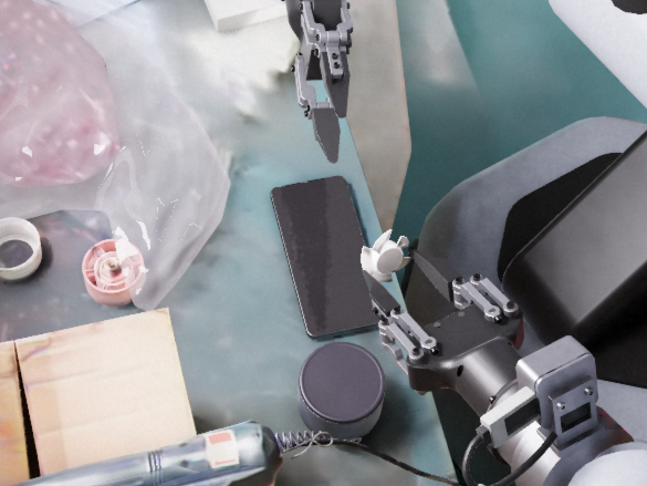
Q: what is distance of the electric screwdriver at 206,457 to the camera
I need it in m.
A: 0.90
Q: If I drew a straight line from the black phone at 302,216 to the clear plastic bag at 115,134, how long would it be? I need it in m.
A: 0.19
Q: For this image, is the clear plastic bag at 115,134 less than 3 meters away from the camera? (yes/no)
A: yes
Q: Please report the distance between the lens and the spot at pixel 540,144. I need it in m.
A: 1.77
Q: Camera-to-black phone at 302,216 range? I need it in m.
A: 1.24
